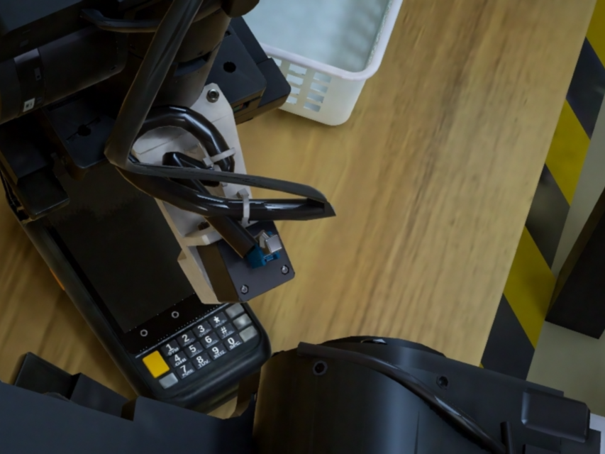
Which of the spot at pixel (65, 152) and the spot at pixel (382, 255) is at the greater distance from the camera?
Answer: The spot at pixel (382, 255).
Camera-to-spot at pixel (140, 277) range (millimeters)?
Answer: About 1055 mm.
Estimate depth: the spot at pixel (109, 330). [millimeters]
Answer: 1043 mm or so.
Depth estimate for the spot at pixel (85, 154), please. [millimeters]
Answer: 938 mm.
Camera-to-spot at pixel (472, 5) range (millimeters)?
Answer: 1167 mm or so.
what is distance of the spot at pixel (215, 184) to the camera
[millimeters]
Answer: 932 mm, roughly.
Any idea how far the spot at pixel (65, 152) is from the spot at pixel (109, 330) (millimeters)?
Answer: Estimated: 133 mm.
